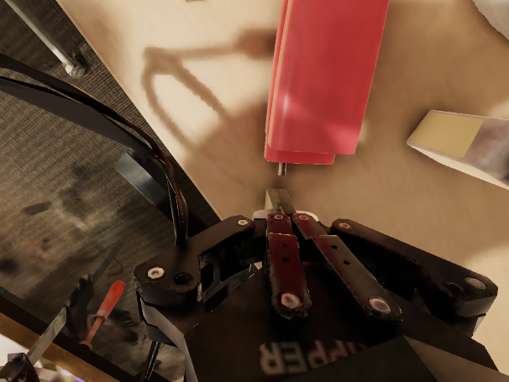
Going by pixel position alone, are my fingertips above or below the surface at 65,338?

above

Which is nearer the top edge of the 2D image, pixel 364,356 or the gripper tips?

the gripper tips

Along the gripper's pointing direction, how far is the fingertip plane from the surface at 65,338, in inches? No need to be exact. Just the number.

3

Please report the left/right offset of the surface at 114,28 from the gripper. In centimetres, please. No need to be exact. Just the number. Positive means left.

9

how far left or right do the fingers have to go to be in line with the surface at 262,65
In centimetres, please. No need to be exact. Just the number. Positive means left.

1

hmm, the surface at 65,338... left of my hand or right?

left

